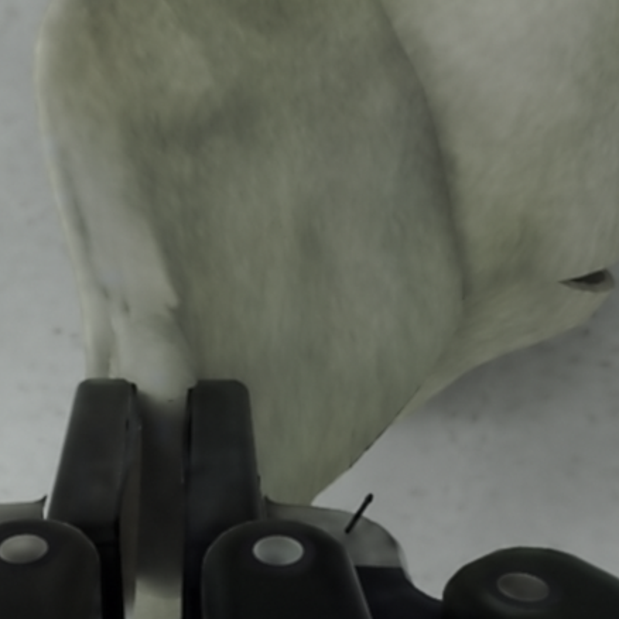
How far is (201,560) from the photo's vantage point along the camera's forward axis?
0.115 meters

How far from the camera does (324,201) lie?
193 millimetres

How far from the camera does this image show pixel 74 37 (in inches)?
6.29

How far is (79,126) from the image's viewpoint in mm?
158

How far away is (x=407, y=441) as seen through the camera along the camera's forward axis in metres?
0.325

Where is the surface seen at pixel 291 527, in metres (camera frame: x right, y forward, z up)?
(-0.002, 0.109, -0.018)

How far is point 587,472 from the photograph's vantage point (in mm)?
331

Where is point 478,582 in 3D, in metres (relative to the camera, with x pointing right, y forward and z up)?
(0.013, 0.103, -0.021)

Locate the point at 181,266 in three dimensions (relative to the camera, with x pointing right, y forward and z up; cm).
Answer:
(-1.6, 15.8, 0.5)

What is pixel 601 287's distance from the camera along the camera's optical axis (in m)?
0.245

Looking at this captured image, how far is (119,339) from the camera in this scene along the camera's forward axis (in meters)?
0.149

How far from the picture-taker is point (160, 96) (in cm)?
16.6
